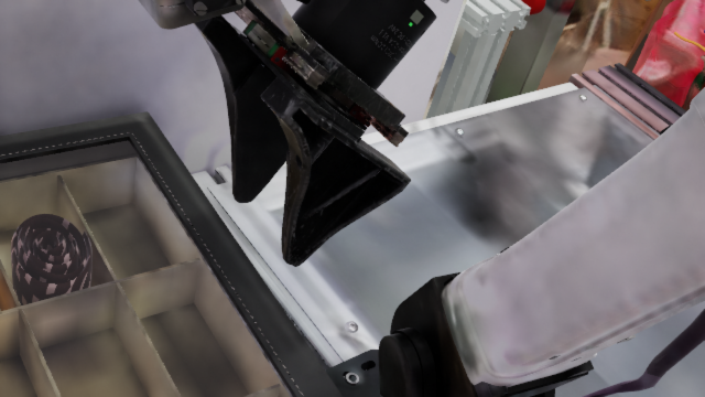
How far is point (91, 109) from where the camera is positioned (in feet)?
1.924

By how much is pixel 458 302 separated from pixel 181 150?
333 millimetres

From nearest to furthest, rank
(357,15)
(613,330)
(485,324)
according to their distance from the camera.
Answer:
1. (613,330)
2. (485,324)
3. (357,15)

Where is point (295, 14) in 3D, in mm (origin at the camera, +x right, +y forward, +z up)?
(-28, 430, 91)

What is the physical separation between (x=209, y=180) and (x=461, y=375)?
1.123 ft

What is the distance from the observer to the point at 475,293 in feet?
1.283

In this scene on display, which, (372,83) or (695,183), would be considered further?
(372,83)

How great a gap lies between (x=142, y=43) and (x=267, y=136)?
0.144 metres

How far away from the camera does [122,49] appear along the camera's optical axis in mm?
570

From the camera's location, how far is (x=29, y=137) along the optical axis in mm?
557

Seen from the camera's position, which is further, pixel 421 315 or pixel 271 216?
pixel 271 216

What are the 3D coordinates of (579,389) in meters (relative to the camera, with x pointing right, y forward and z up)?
(0.160, 0.608, -0.135)

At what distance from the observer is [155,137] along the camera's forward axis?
58.6 centimetres

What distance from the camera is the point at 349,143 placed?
1.341 feet

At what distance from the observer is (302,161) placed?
16.10 inches

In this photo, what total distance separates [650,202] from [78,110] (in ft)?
1.336

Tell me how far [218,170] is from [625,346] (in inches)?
13.61

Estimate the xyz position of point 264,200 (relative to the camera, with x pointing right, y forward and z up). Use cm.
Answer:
(-6.9, 68.3, -0.1)

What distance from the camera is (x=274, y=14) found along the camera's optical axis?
1.262 feet

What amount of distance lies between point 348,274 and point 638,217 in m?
0.357

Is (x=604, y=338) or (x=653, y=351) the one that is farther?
(x=653, y=351)

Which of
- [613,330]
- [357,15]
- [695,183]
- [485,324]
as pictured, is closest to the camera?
[695,183]

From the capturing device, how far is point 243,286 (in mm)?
501
